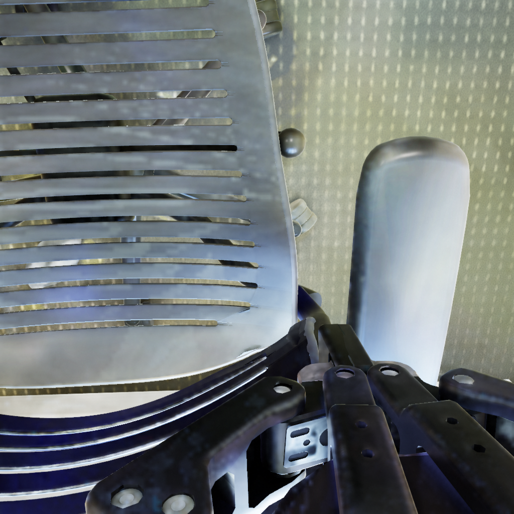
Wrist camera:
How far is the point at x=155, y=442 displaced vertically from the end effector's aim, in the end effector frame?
Down 0.158 m
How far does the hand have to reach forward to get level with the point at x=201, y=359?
0.336 m
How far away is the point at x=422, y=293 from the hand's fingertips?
0.085 m
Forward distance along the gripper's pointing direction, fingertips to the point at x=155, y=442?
0.171 m
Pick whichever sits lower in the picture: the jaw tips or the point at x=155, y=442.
The point at x=155, y=442
